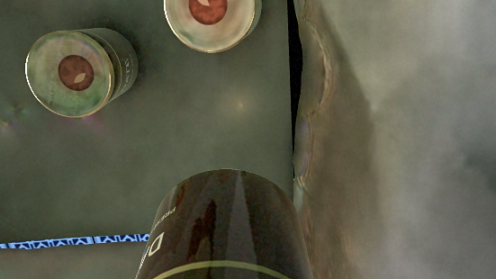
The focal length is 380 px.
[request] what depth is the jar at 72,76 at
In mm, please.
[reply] 211 mm
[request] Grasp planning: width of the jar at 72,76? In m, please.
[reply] 0.048 m
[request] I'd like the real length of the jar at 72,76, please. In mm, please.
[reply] 70 mm
